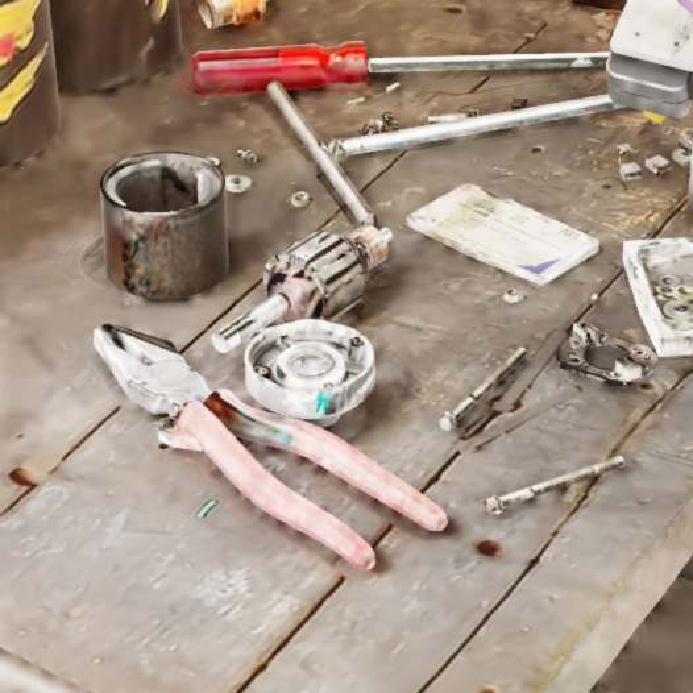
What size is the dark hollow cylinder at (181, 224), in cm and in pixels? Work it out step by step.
Real size ≈ 5.8 cm
Edges: (102, 227), (226, 223)
Size in pixels = √((226 − 102)² + (227 − 223)²) = 124 px
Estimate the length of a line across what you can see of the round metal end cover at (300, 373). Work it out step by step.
Real size ≈ 5.7 cm
Edges: (245, 373), (375, 373)
Size in pixels = 375 − 245 = 130 px
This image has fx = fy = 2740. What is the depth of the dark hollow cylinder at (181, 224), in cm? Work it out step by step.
Depth = focal length × real size / size in pixels = 2740 × 5.8 / 124 = 128.2 cm
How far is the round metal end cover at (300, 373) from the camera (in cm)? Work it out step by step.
Depth = focal length × real size / size in pixels = 2740 × 5.7 / 130 = 120.1 cm
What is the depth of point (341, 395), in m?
1.193
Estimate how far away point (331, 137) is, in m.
1.425
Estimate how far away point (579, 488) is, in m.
1.190
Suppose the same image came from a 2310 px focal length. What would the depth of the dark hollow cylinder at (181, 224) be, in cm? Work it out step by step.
Depth = focal length × real size / size in pixels = 2310 × 5.8 / 124 = 108.0 cm
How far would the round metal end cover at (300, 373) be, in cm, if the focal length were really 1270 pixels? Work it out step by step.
Depth = focal length × real size / size in pixels = 1270 × 5.7 / 130 = 55.7 cm
